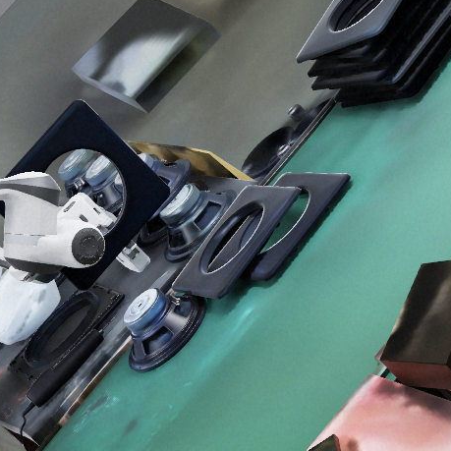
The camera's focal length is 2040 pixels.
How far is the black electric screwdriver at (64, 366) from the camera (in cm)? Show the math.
Physical size ~ 25.7 cm
Edges: (30, 401), (116, 315)
Size in pixels = sqrt((116 - 30)**2 + (401 - 315)**2) = 122 px
Depth = focal length * physical size / size in pixels = 2040 * 25.7 / 122 = 429.7 cm
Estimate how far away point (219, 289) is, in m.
4.004
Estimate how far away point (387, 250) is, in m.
3.711
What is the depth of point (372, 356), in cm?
346.6
